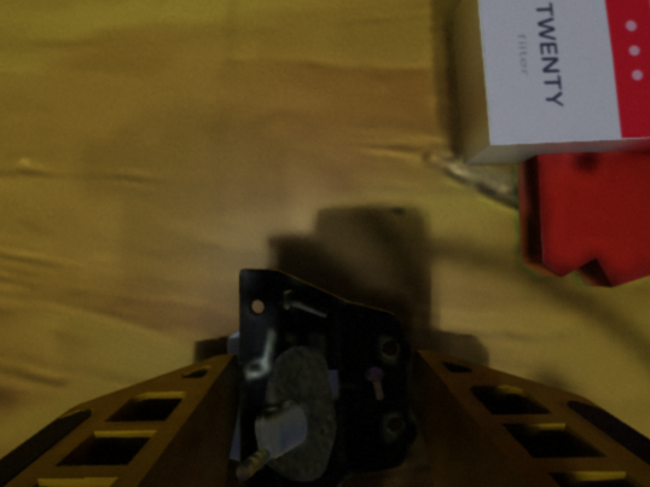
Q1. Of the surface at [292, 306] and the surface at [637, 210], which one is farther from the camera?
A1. surface at [637, 210]

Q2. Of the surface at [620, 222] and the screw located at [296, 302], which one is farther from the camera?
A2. surface at [620, 222]

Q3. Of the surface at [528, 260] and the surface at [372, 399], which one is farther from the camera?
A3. surface at [528, 260]

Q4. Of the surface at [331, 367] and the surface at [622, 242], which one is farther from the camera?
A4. surface at [622, 242]

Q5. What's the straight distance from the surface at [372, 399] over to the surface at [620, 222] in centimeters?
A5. 10.8

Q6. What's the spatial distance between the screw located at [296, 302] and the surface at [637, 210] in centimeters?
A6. 12.6

